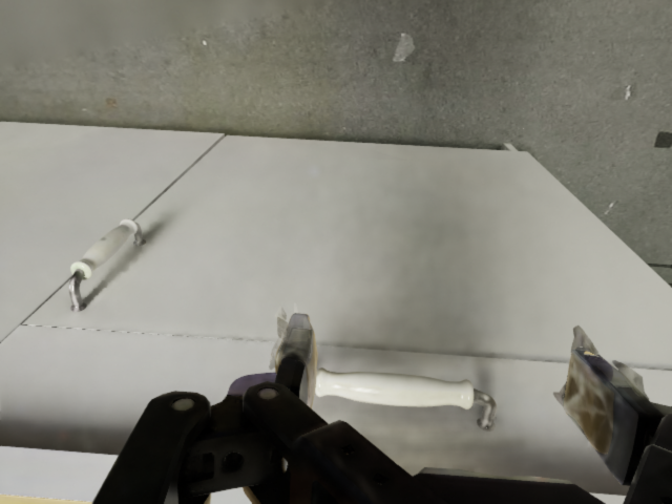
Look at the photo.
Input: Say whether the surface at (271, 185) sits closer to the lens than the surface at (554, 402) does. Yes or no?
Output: no
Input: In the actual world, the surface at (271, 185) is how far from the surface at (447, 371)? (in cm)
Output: approx. 43.5 centimeters
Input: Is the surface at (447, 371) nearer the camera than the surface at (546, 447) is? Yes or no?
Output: no
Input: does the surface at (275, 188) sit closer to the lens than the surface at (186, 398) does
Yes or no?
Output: no
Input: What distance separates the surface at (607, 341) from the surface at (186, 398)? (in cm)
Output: approx. 39.7 centimeters
